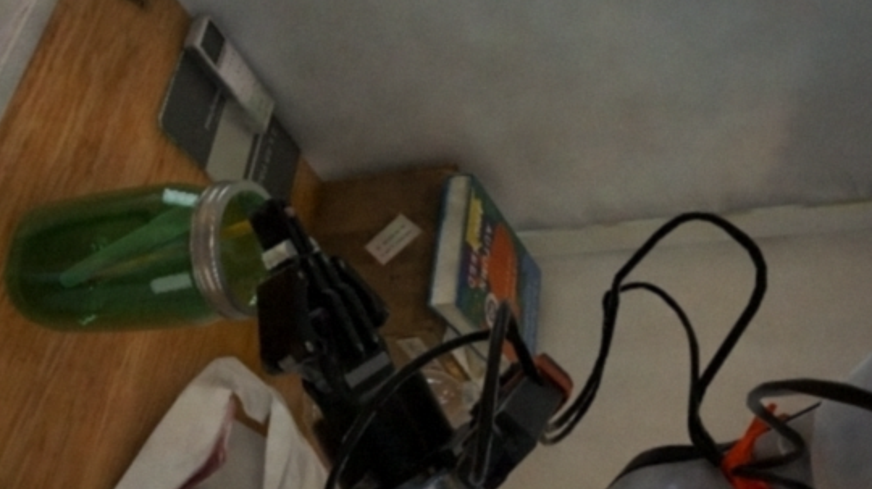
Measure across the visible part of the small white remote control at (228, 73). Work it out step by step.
True span ≈ 13.0 cm
Edges: (192, 24), (267, 125)
Apparent span = √((267 − 192)² + (125 − 24)²) = 126 px
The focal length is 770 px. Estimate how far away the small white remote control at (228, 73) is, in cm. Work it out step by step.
Distance = focal length × true span ÷ apparent span = 770 × 13.0 ÷ 126 = 79.4 cm
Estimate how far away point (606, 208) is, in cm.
94.3
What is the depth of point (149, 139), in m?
0.659
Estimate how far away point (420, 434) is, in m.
0.423
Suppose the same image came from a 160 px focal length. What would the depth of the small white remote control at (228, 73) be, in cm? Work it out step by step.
Distance = focal length × true span ÷ apparent span = 160 × 13.0 ÷ 126 = 16.5 cm
